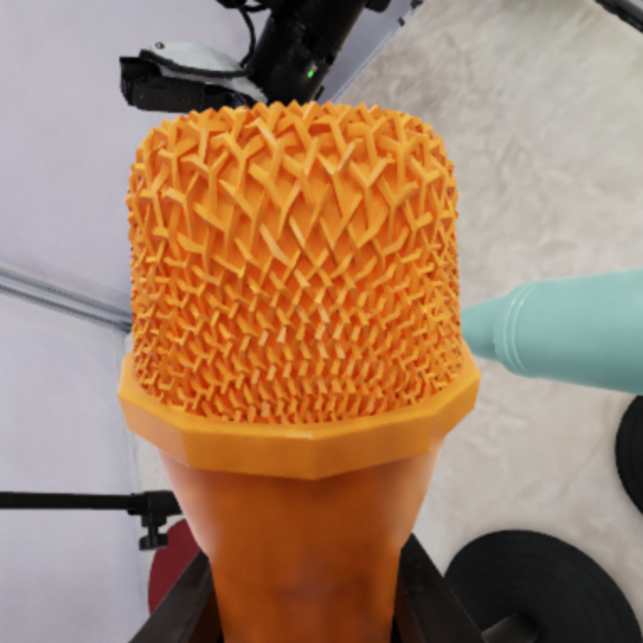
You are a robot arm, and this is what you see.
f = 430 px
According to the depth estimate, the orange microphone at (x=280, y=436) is 3.9 cm from the camera.
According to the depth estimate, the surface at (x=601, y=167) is 33.9 cm from the camera.
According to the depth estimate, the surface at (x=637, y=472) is 24.9 cm from the camera.
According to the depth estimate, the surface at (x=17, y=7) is 48.2 cm from the camera.
